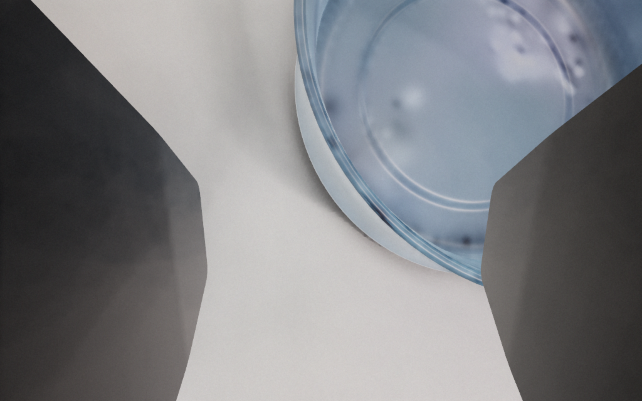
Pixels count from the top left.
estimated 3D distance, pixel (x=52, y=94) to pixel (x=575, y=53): 19.5 cm
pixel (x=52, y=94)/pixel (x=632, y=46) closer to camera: pixel (x=52, y=94)
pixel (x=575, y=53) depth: 20.6 cm
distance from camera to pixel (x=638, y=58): 19.5 cm
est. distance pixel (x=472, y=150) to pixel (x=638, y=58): 5.2 cm
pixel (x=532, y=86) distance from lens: 20.1 cm
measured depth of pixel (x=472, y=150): 19.5 cm
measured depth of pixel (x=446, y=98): 19.6 cm
